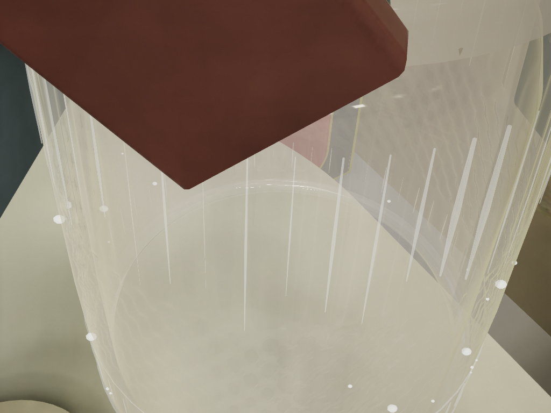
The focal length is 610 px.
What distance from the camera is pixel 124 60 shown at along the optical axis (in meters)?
0.040

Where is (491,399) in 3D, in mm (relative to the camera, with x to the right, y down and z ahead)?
(80, 72, 228)

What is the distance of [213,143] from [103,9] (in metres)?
0.012

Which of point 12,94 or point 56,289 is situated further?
point 56,289

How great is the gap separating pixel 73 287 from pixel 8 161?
196 millimetres

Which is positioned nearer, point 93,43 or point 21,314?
point 93,43

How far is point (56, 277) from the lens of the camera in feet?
0.855

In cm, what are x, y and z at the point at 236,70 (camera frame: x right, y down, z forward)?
(-0.2, -0.9, 3.9)

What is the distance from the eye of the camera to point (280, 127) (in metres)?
0.042

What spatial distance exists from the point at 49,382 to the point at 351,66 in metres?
0.223

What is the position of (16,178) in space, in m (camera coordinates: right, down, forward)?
(-0.032, -0.003, 0.075)

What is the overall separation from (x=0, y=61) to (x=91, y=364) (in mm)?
185

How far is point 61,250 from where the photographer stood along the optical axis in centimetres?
27.1

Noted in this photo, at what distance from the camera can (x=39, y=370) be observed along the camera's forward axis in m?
0.231

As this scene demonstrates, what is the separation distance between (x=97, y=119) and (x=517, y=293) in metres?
0.758

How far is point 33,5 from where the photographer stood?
1.47 inches

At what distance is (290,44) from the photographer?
0.037 metres

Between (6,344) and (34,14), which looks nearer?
(34,14)

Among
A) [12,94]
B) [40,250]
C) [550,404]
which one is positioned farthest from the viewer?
[40,250]

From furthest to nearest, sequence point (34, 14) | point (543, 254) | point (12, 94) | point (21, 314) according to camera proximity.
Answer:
1. point (543, 254)
2. point (21, 314)
3. point (12, 94)
4. point (34, 14)

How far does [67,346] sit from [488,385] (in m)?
0.163

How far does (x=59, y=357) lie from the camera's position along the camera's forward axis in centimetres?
23.5

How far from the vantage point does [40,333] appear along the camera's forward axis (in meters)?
0.242
